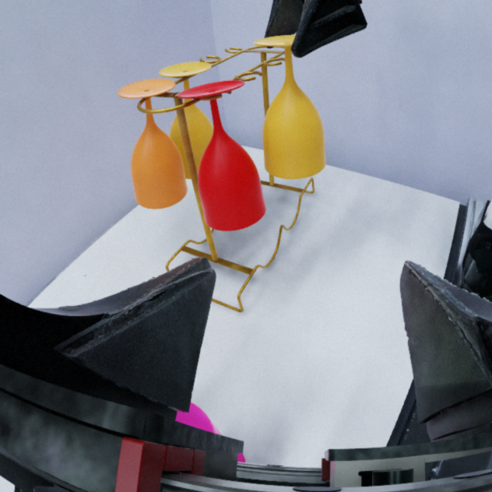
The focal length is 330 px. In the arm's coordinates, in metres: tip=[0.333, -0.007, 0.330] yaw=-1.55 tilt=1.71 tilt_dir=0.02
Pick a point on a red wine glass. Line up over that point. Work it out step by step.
Red wine glass: pixel (235, 206)
Where the gripper would land: (308, 431)
Error right in the picture ≈ -0.087 m
Error up in the picture ≈ 0.194 m
Picture right, in the arm's axes = (cos(yaw), sin(yaw)) = (cos(-1.55), sin(-1.55)) = (0.021, -1.000)
Picture up, in the arm's axes = (-sin(yaw), cos(yaw)) = (1.000, 0.021)
Move = error right × picture right + error up × picture up = -0.087 × (0.021, -1.000) + 0.194 × (1.000, 0.021) = (0.192, 0.091) m
Goal = tip + move = (0.333, -0.007) + (0.192, 0.091) = (0.525, 0.084) m
Distance to move = √(0.192² + 0.091²) = 0.212 m
Lined up already (within 0.02 m)? 0.212 ≥ 0.02, so no
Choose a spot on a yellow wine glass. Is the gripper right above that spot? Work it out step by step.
Yellow wine glass: pixel (288, 136)
Where the gripper would land: (308, 431)
Error right in the picture ≈ -0.026 m
Error up in the picture ≈ 0.247 m
Picture right, in the arm's axes = (cos(yaw), sin(yaw)) = (cos(-1.55), sin(-1.55)) = (0.021, -1.000)
Picture up, in the arm's axes = (-sin(yaw), cos(yaw)) = (1.000, 0.021)
Move = error right × picture right + error up × picture up = -0.026 × (0.021, -1.000) + 0.247 × (1.000, 0.021) = (0.246, 0.031) m
Goal = tip + move = (0.333, -0.007) + (0.246, 0.031) = (0.579, 0.024) m
Distance to move = √(0.246² + 0.031²) = 0.248 m
Lined up (within 0.02 m)? 0.248 ≥ 0.02, so no
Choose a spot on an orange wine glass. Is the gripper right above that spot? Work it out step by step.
Orange wine glass: pixel (162, 178)
Where the gripper would land: (308, 431)
Error right in the picture ≈ -0.198 m
Error up in the picture ≈ 0.242 m
Picture right, in the arm's axes = (cos(yaw), sin(yaw)) = (cos(-1.55), sin(-1.55)) = (0.021, -1.000)
Picture up, in the arm's axes = (-sin(yaw), cos(yaw)) = (1.000, 0.021)
Move = error right × picture right + error up × picture up = -0.198 × (0.021, -1.000) + 0.242 × (1.000, 0.021) = (0.238, 0.203) m
Goal = tip + move = (0.333, -0.007) + (0.238, 0.203) = (0.571, 0.196) m
Distance to move = √(0.238² + 0.203²) = 0.313 m
Lined up (within 0.02 m)? 0.313 ≥ 0.02, so no
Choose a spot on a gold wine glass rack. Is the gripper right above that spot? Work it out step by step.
Gold wine glass rack: pixel (188, 152)
Where the gripper would land: (308, 431)
Error right in the picture ≈ -0.157 m
Error up in the picture ≈ 0.257 m
Picture right, in the arm's axes = (cos(yaw), sin(yaw)) = (cos(-1.55), sin(-1.55)) = (0.021, -1.000)
Picture up, in the arm's axes = (-sin(yaw), cos(yaw)) = (1.000, 0.021)
Move = error right × picture right + error up × picture up = -0.157 × (0.021, -1.000) + 0.257 × (1.000, 0.021) = (0.254, 0.162) m
Goal = tip + move = (0.333, -0.007) + (0.254, 0.162) = (0.587, 0.155) m
Distance to move = √(0.254² + 0.162²) = 0.301 m
Lined up (within 0.02 m)? 0.301 ≥ 0.02, so no
